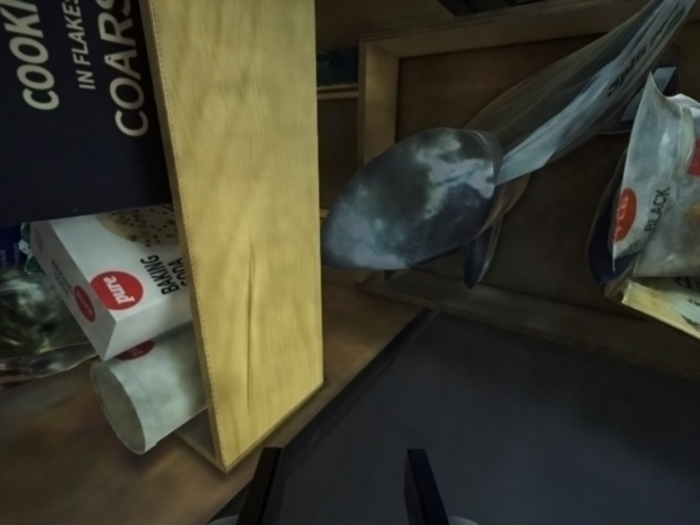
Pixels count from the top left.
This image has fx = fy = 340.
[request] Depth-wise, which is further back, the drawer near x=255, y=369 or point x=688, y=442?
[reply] point x=688, y=442
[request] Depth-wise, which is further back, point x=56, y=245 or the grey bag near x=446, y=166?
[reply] the grey bag near x=446, y=166
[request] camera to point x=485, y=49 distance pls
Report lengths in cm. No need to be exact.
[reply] 42 centimetres
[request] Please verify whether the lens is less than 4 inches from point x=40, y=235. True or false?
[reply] false
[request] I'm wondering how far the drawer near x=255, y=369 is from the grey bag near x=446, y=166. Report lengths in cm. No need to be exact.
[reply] 21 centimetres
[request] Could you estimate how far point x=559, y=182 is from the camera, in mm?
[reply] 414 millimetres
